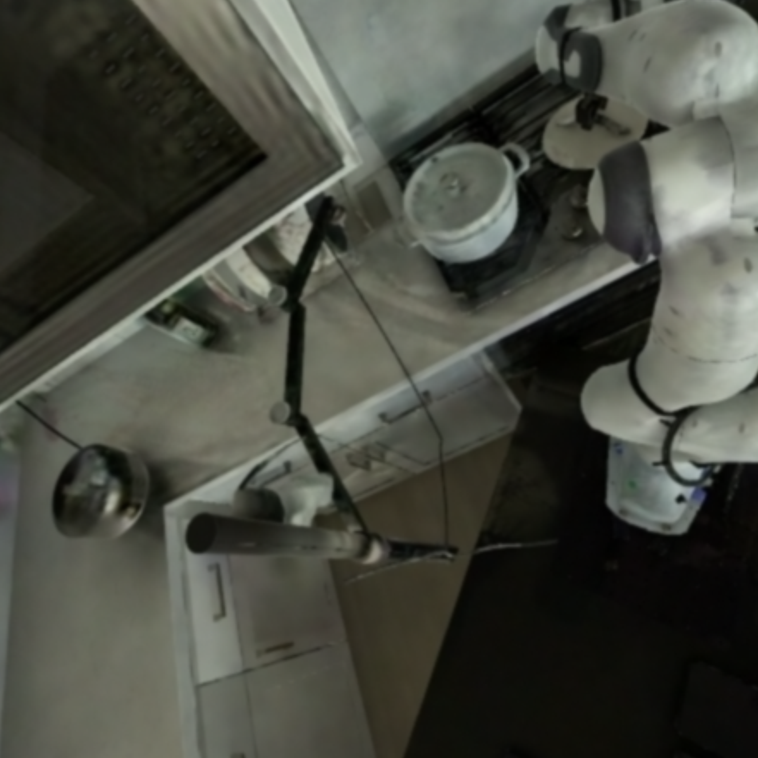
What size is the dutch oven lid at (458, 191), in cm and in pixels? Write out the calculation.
Real size ≈ 23.6 cm
Opposite edges: (414, 236), (500, 151)
Apparent size = √((500 − 414)² + (236 − 151)²) = 121 px
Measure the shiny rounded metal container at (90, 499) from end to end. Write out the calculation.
Real size ≈ 24.7 cm
Opposite edges: (100, 443), (100, 539)
Apparent size = 539 − 443 = 96 px
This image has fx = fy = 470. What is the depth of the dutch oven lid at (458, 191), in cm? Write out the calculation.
Depth = focal length × real size ÷ apparent size = 470 × 23.6 ÷ 121 = 91.7 cm
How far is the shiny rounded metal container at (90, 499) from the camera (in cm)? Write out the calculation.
Depth = focal length × real size ÷ apparent size = 470 × 24.7 ÷ 96 = 120.9 cm
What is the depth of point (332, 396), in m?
1.15
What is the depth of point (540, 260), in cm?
101.1
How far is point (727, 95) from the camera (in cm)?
42.9
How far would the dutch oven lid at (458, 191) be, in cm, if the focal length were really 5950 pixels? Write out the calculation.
Depth = focal length × real size ÷ apparent size = 5950 × 23.6 ÷ 121 = 1160.5 cm
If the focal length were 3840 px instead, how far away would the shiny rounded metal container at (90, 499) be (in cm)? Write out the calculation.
Depth = focal length × real size ÷ apparent size = 3840 × 24.7 ÷ 96 = 988.0 cm
